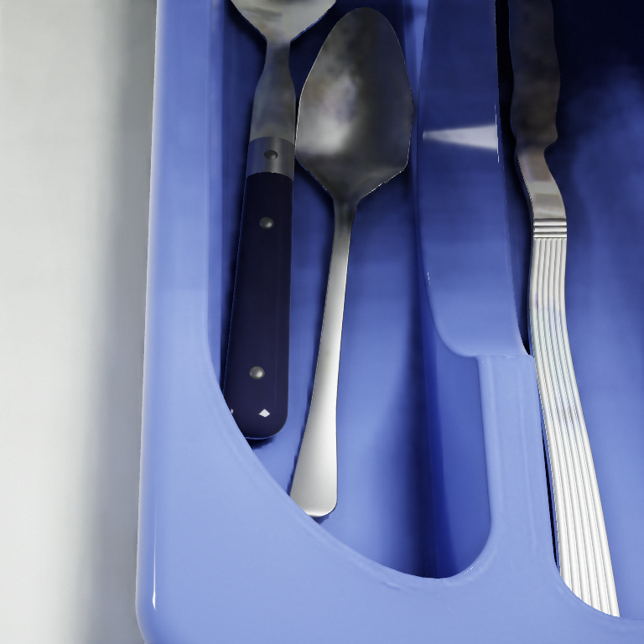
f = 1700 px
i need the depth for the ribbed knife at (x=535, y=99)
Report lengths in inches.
17.1 inches
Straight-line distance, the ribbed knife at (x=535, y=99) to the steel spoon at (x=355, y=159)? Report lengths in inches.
2.0 inches
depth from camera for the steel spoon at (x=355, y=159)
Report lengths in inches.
16.7 inches
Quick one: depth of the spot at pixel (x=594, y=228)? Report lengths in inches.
16.5 inches
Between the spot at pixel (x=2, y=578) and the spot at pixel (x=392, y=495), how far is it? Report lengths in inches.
3.4 inches
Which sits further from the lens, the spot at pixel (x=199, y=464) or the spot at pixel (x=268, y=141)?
the spot at pixel (x=268, y=141)
